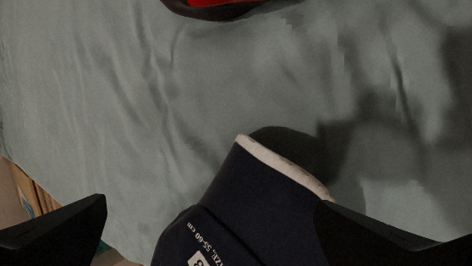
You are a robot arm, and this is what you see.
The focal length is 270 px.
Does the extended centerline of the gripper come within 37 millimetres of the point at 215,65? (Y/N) N
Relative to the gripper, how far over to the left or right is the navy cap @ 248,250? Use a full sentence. I need to move sideways to line up with the navy cap @ 248,250, and the move is 31 millimetres to the right.
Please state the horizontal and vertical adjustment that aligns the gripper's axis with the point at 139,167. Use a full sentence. In the end effector's frame, pointing the fingers straight at the point at 139,167 calls for a shift of 91 millimetres to the left and 87 millimetres down.
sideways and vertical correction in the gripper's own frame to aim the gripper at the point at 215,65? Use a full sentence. The in-plane displacement from the gripper axis to the point at 215,65 amounts to 11 millimetres to the right and 56 millimetres up.
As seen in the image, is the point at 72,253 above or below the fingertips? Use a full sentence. In the image, the point at 72,253 is below the fingertips.
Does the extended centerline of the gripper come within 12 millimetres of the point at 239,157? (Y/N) N
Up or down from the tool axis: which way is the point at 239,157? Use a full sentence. In the gripper frame, the vertical direction toward the point at 239,157 is down.
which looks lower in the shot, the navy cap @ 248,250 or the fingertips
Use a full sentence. In the shot, the navy cap @ 248,250 appears lower than the fingertips.
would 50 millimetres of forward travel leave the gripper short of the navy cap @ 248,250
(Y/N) Y
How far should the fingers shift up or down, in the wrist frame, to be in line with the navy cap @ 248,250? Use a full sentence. In the wrist view, the vertical jog that puts the tool tip in line with the navy cap @ 248,250 is 74 millimetres down.
